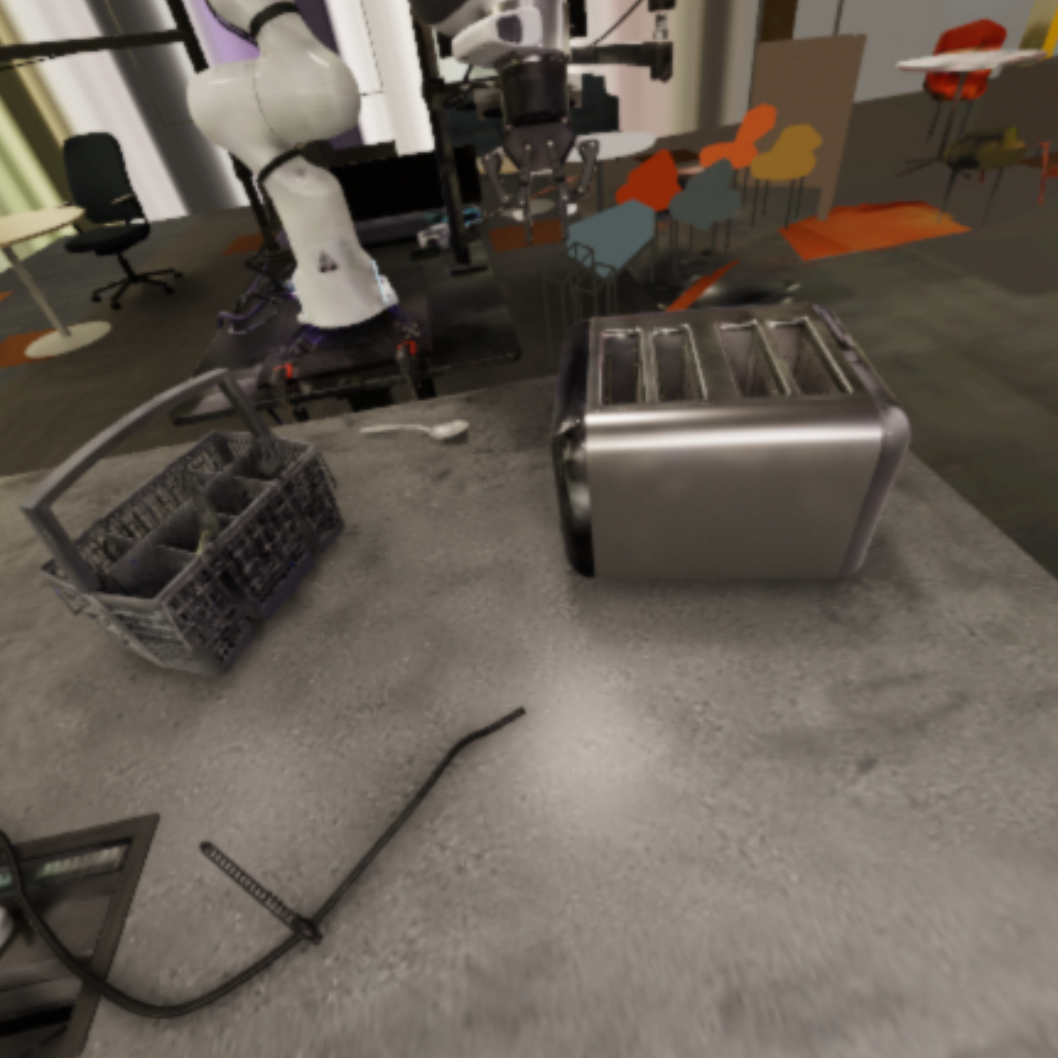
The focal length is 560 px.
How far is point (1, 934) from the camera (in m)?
0.401
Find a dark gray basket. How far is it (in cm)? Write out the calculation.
Pixel: (148, 612)
Edges: (91, 439), (279, 606)
Size in pixels = √((279 - 91)² + (606 - 439)²) = 251 px
Real size ≈ 22.5 cm
Distance from the camera = focal length · real size / size in pixels = 560 · 22.5 / 251 = 50.2 cm
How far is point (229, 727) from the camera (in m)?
0.491
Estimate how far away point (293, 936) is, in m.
0.365
